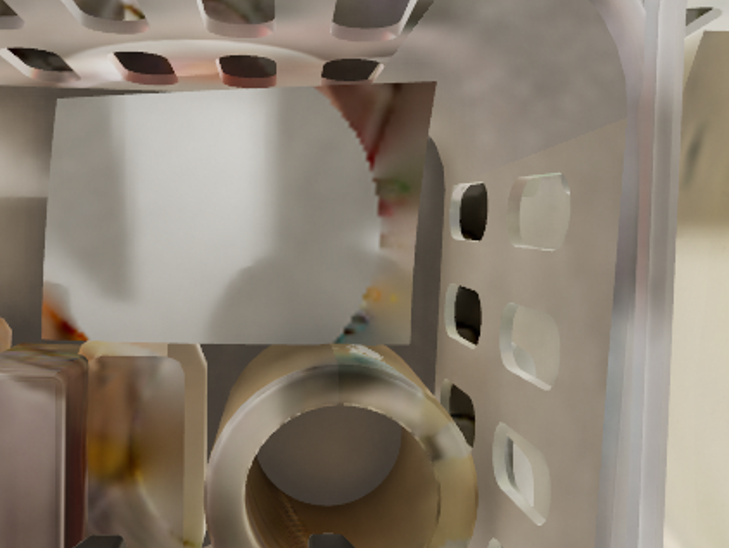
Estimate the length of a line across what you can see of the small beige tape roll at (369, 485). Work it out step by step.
Physical span ≈ 4.0 cm
Edges: (203, 485), (478, 485)
Apparent span = 478 − 203 = 275 px
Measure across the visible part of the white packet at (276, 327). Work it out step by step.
Physical span ≈ 6.1 cm
Edges: (41, 319), (410, 333)
Apparent span = √((410 − 41)² + (333 − 319)²) = 369 px
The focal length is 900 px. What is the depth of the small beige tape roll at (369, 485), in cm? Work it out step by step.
Distance = focal length × physical span / apparent span = 900 × 4.0 / 275 = 13.1 cm
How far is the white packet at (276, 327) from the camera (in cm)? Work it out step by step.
Distance = focal length × physical span / apparent span = 900 × 6.1 / 369 = 14.9 cm
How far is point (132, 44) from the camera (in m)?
0.129
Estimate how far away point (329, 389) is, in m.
0.128
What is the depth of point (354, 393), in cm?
12.8
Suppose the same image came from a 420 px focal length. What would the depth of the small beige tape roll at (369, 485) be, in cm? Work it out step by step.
Distance = focal length × physical span / apparent span = 420 × 4.0 / 275 = 6.1 cm
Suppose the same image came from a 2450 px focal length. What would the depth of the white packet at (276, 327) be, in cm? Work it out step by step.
Distance = focal length × physical span / apparent span = 2450 × 6.1 / 369 = 40.5 cm
